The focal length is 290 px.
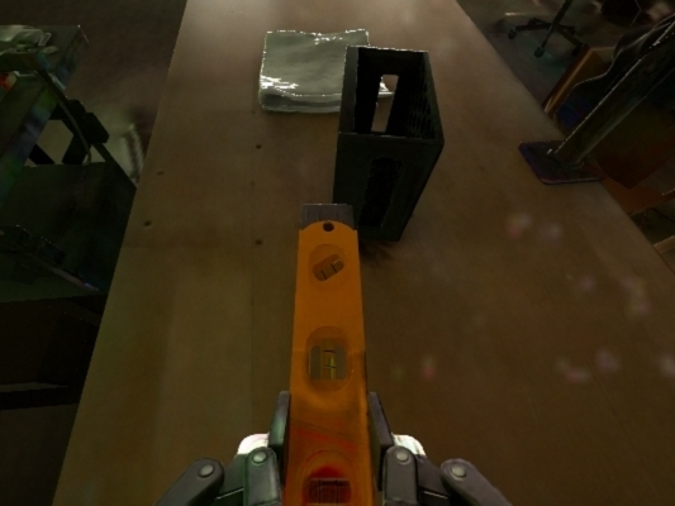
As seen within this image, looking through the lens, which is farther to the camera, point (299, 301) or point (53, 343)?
point (53, 343)

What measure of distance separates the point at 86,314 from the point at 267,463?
0.860 m

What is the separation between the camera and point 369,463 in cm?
13.4

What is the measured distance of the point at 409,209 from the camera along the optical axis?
275 millimetres

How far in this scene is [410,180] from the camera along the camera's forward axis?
24.2cm

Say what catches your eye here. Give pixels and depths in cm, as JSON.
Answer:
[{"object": "black box", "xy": [417, 151], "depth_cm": 21.6}]

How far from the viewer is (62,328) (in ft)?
2.724

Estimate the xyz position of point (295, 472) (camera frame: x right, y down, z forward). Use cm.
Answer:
(-1.9, 10.0, 13.1)

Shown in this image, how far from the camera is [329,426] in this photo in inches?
5.55

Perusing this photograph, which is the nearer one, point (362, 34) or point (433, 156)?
point (433, 156)

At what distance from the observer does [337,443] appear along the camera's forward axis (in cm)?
13.8

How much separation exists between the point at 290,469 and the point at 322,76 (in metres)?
0.512

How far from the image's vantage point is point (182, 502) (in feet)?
0.289

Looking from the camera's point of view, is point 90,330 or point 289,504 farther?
point 90,330

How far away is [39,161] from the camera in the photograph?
459 mm

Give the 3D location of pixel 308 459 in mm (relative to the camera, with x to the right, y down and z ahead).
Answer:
(-14, 97, 134)

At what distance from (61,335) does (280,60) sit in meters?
1.001

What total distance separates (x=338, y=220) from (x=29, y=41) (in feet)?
1.963
